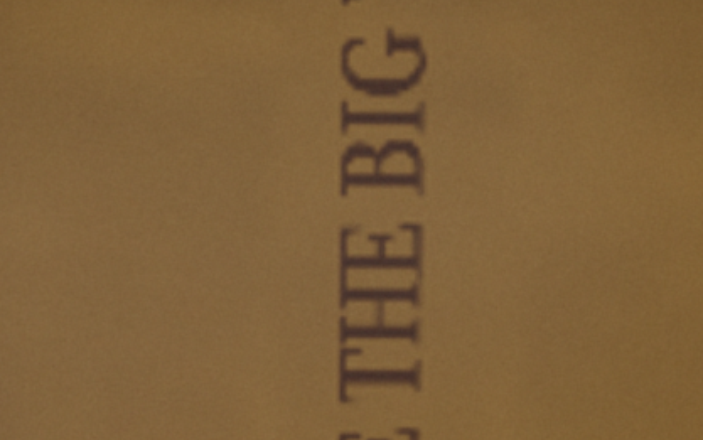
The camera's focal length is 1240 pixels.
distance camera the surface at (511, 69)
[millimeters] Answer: 78
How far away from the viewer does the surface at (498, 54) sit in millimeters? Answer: 78
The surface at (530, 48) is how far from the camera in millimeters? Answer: 78
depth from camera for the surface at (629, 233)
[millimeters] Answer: 79
